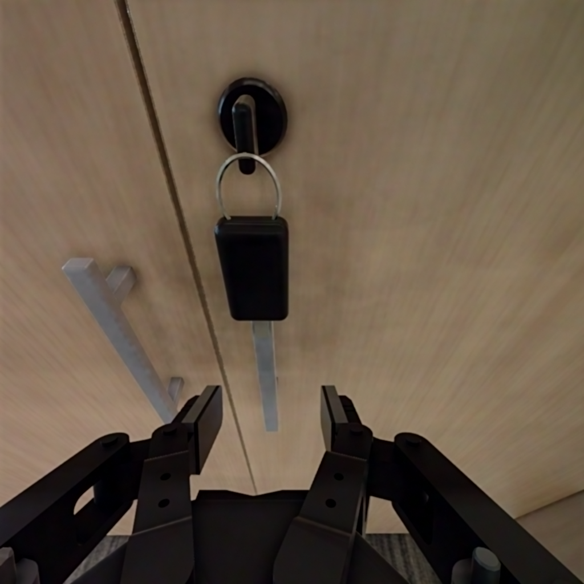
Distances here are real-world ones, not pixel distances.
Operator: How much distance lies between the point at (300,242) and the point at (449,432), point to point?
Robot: 25 cm
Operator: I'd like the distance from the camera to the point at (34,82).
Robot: 9 cm
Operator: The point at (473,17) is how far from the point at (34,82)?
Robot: 13 cm
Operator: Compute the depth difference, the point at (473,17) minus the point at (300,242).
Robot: -5 cm
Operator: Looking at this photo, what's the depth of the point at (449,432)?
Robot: 27 cm
